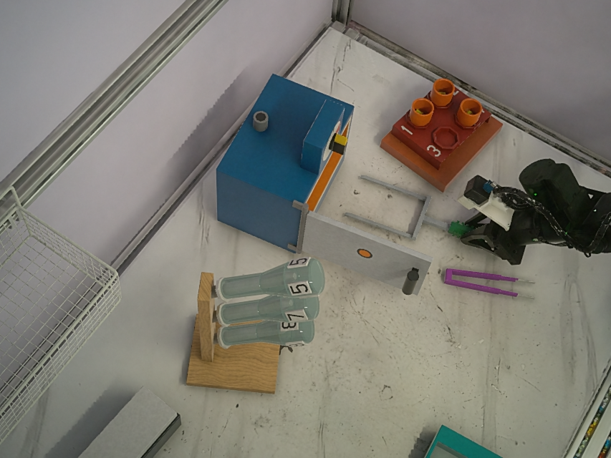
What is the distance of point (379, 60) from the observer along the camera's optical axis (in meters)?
1.686

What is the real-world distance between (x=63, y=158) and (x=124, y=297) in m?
0.386

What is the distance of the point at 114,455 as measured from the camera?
1.256 metres

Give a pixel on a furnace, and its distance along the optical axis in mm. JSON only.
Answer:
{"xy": [304, 155], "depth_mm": 1347}

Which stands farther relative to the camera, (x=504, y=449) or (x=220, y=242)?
(x=220, y=242)

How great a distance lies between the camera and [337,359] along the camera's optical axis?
1.404m

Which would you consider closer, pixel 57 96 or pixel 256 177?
pixel 57 96

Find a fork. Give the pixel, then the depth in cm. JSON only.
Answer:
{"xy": [460, 229], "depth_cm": 149.6}

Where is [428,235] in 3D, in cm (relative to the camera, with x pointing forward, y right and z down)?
(151.8, 20.0, 1.1)

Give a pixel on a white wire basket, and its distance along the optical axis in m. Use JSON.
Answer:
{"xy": [7, 217], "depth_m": 1.043}

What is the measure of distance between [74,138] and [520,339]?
747 millimetres

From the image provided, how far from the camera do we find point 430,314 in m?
1.451

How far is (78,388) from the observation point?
4.445 feet

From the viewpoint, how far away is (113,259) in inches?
58.24

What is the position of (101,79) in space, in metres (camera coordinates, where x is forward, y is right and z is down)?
(1.133, -0.247, -0.182)

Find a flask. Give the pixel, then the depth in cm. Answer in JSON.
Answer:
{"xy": [309, 282], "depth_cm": 112.1}

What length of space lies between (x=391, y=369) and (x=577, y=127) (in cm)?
58.2

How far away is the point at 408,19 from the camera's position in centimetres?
168.7

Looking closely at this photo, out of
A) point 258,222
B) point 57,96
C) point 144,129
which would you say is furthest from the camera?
point 258,222

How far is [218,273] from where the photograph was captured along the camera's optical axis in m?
1.459

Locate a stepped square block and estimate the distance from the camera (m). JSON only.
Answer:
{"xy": [458, 154], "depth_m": 1.570}

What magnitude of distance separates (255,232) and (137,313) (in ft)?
0.728
